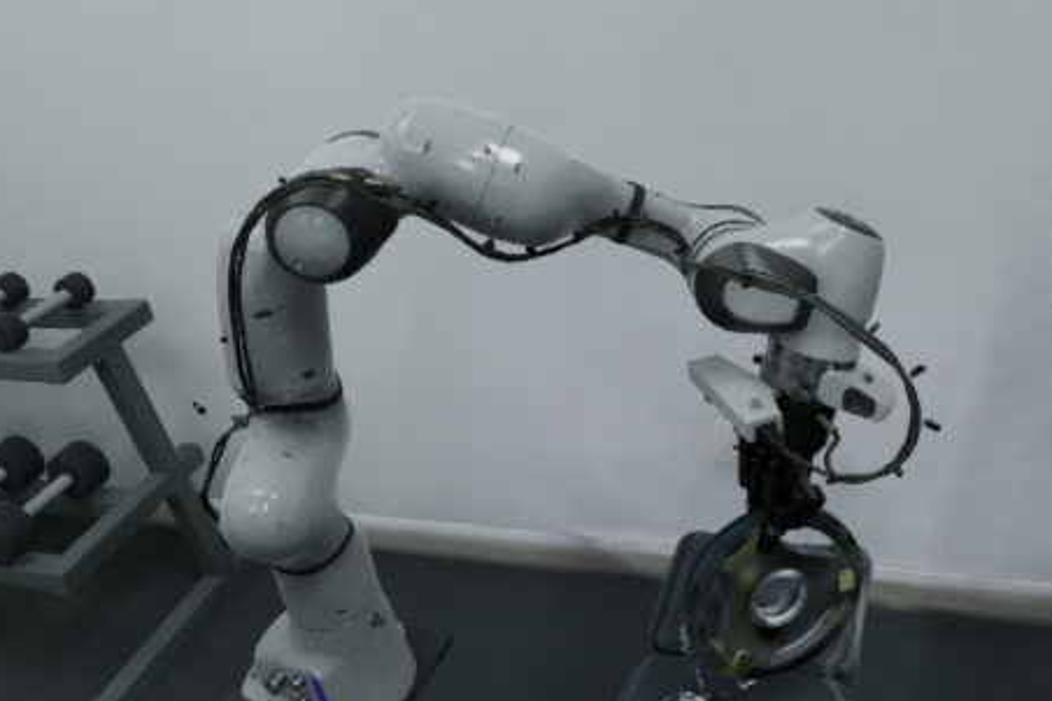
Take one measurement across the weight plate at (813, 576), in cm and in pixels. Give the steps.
True size ~ 20.5 cm
Edge pixels: (702, 659), (839, 521)
Size in pixels = sqrt((839 - 702)**2 + (659 - 521)**2) = 194 px
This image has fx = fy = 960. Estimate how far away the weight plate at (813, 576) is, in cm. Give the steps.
Distance from the camera = focal length * true size / size in pixels = 960 * 20.5 / 194 = 101.4 cm
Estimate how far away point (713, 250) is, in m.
0.898
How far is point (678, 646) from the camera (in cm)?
121.6
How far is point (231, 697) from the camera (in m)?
1.215
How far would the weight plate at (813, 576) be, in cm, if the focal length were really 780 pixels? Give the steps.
Distance from the camera = focal length * true size / size in pixels = 780 * 20.5 / 194 = 82.4 cm
